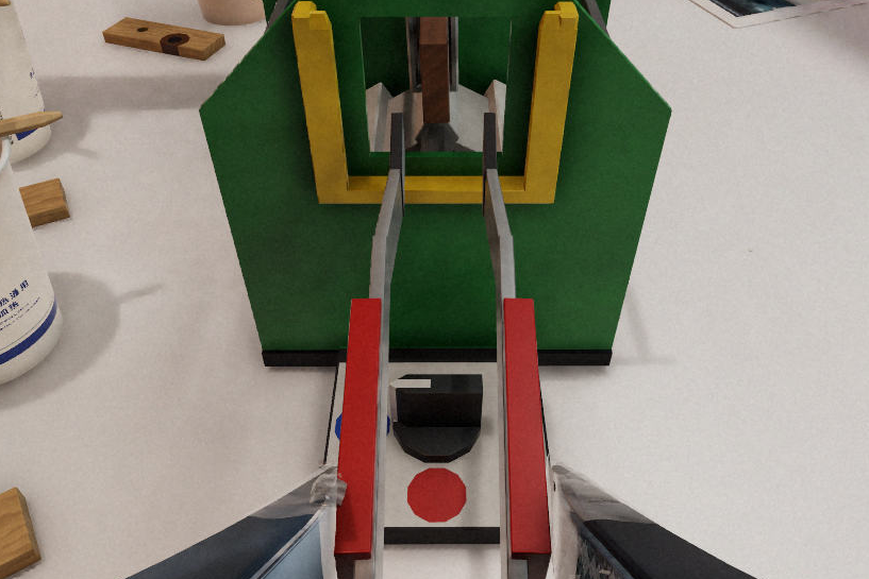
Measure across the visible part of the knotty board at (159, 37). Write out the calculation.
Physical size ≈ 8.3 cm
Edges: (106, 28), (221, 48)
Size in the image = √((221 - 106)² + (48 - 28)²) = 117 px
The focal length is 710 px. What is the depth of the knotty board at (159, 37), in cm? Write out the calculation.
Distance from the camera = focal length · physical size / size in the image = 710 · 8.3 / 117 = 50.4 cm
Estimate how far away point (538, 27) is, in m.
0.19
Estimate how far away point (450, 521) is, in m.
0.22
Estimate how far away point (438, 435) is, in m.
0.24
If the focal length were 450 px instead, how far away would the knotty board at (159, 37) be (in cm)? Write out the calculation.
Distance from the camera = focal length · physical size / size in the image = 450 · 8.3 / 117 = 31.9 cm
